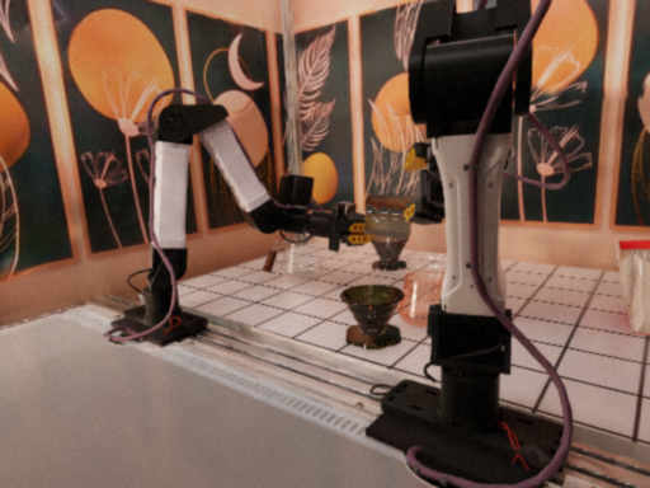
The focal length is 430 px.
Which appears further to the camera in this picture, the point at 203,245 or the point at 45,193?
the point at 203,245

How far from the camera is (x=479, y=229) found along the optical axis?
394mm

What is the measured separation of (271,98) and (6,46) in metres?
0.761

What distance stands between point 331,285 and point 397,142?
54.0cm

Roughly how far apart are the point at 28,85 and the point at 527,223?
1.225 metres

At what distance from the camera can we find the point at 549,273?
3.476ft

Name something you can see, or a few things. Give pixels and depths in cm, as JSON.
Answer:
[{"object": "clear glass pot", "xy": [297, 263], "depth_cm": 110.3}, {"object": "white coffee filter", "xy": [635, 272], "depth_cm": 77.5}, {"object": "dark green dripper", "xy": [366, 299], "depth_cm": 76.9}]

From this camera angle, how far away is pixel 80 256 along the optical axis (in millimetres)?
1031

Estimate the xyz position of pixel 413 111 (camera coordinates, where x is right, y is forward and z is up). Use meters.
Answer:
(0.072, 0.354, 0.108)

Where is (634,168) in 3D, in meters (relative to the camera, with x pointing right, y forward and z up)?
(0.711, 0.999, 0.174)

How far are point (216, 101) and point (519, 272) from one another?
979 mm

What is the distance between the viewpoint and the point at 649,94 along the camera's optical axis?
3.139 ft

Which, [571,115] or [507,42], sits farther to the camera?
[571,115]

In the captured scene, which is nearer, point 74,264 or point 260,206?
point 260,206

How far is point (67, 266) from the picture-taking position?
39.76 inches

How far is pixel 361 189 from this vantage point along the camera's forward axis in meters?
1.458

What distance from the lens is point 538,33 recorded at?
1.061 meters

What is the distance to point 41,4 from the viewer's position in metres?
0.926
